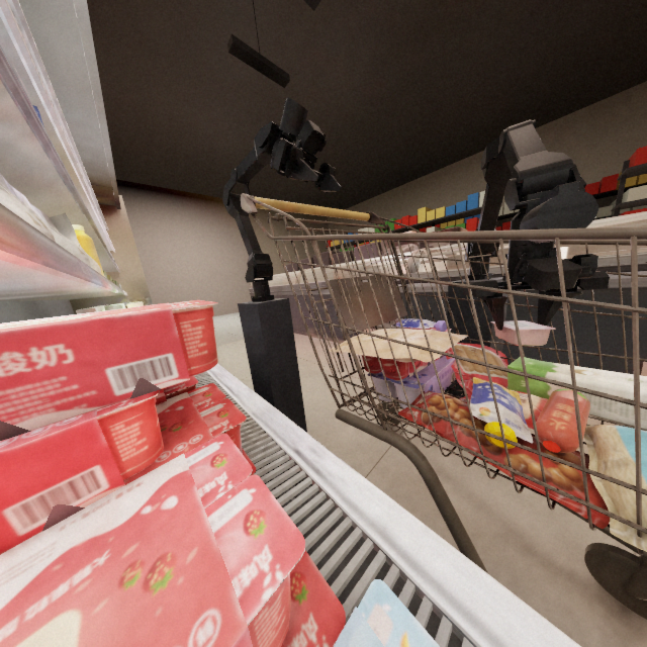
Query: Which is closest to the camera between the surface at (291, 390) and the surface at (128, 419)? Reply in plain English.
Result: The surface at (128, 419) sits closer.
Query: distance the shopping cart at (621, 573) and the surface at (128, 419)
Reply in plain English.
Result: I get 89.6 cm.
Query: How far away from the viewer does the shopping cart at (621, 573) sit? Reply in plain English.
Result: Around 40.4 cm.
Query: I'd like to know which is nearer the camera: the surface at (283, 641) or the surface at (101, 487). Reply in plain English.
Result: The surface at (283, 641) is in front.
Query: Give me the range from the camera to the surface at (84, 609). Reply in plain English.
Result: 8.8 cm from the camera.
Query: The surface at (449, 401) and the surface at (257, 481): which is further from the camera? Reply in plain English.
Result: I think the surface at (449, 401).
